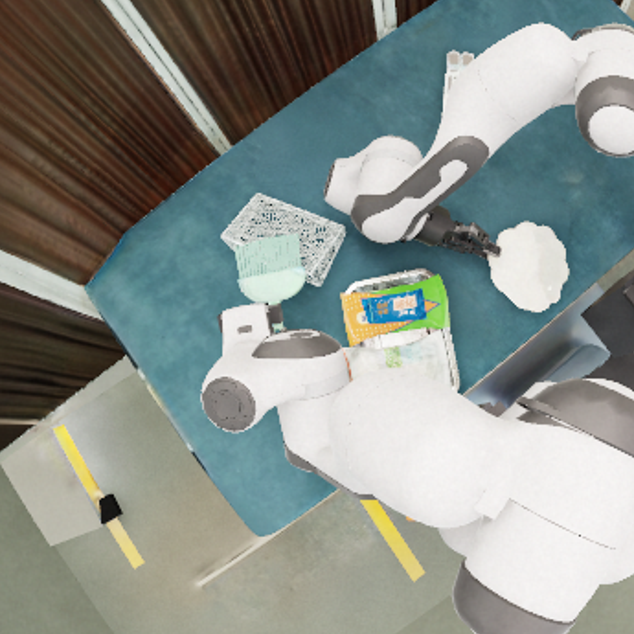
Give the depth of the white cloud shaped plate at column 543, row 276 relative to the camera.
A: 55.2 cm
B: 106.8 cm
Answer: B: 106.8 cm
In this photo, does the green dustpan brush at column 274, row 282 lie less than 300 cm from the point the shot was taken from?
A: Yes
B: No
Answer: A: Yes
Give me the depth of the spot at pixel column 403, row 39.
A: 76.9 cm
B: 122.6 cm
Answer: B: 122.6 cm
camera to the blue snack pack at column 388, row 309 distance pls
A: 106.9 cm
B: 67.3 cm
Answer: A: 106.9 cm
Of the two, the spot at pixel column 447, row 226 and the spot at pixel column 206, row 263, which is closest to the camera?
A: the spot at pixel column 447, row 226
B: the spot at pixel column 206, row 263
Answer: A: the spot at pixel column 447, row 226
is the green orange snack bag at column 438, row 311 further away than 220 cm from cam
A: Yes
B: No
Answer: B: No
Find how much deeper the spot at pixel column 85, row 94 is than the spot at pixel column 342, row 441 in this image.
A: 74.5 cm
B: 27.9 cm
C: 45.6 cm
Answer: C: 45.6 cm
